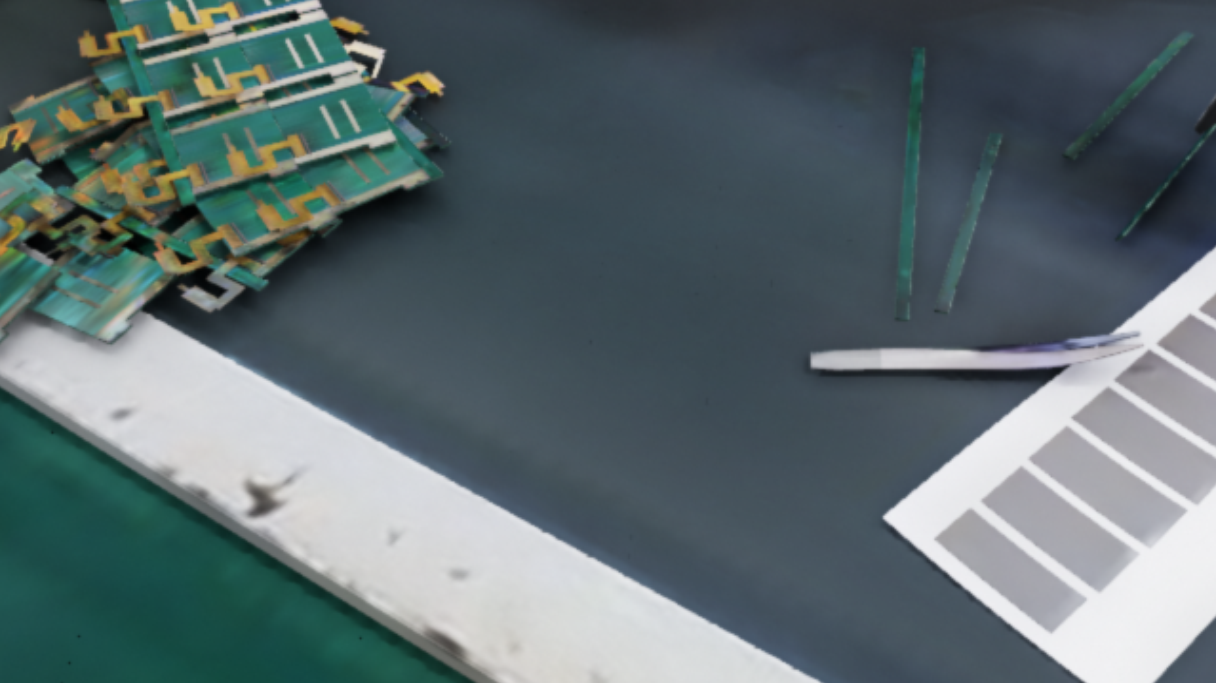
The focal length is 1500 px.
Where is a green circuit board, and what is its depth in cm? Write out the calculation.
Location: (320, 130)
Endpoints: (97, 116), (342, 43)
Span in pixels = √((342 - 97)² + (116 - 43)²) = 256 px
True span ≈ 10.1 cm
Distance from the camera = focal length · true span / span in pixels = 1500 · 10.1 / 256 = 59.2 cm
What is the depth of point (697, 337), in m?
0.54
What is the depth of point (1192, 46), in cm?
66.8
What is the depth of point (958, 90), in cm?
64.5
